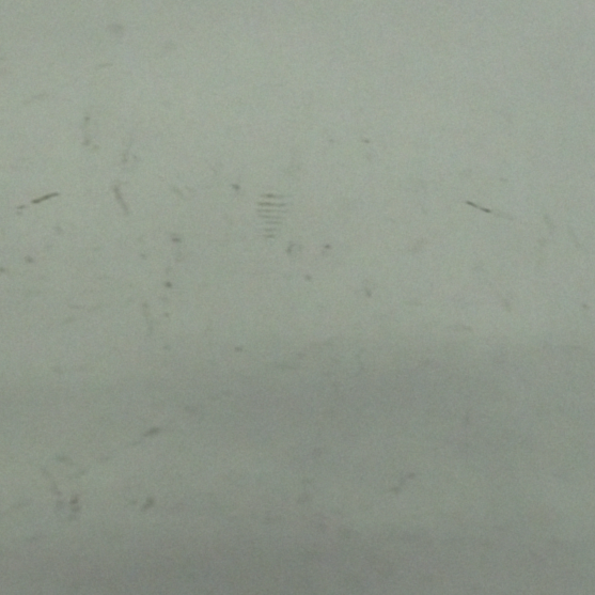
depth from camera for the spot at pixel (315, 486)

147 millimetres

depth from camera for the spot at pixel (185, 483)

144 millimetres

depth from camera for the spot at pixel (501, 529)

146 millimetres

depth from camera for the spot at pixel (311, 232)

198 millimetres

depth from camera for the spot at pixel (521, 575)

139 millimetres

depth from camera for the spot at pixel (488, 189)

221 millimetres

